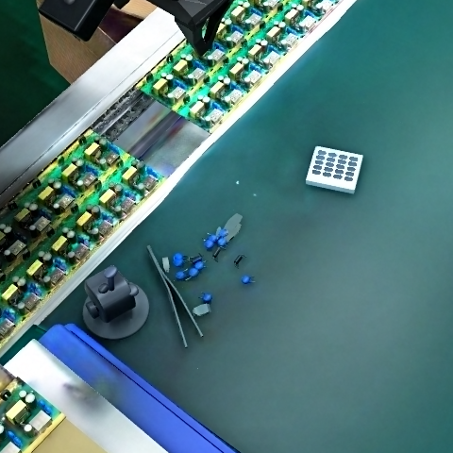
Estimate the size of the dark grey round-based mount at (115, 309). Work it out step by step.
True size: about 6.0 cm
Endpoints: (95, 274), (130, 335)
Size in the image = sqrt((130 - 95)^2 + (335 - 274)^2) = 70 px
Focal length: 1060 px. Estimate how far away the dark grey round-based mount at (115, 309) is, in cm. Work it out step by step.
Depth = focal length * true size / size in the image = 1060 * 6.0 / 70 = 90.9 cm
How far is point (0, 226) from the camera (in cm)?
93.4
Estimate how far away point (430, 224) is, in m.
0.938
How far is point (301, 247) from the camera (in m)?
0.922
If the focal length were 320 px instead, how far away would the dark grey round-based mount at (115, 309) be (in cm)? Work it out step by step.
Depth = focal length * true size / size in the image = 320 * 6.0 / 70 = 27.4 cm
